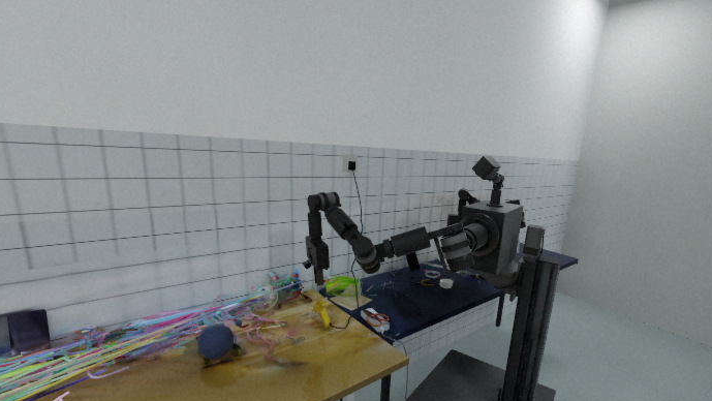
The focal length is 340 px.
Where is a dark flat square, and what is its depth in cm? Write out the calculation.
Pixel: (30, 322)
Edges: (26, 312), (32, 353)
Size in pixels = √((32 - 26)² + (353 - 312)²) = 41 px
True size ≈ 12.6 cm
Distance from the camera = focal length × true size / size in pixels = 340 × 12.6 / 41 = 104.5 cm
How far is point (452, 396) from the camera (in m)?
1.594
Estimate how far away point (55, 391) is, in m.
0.902
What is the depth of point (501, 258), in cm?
133.7
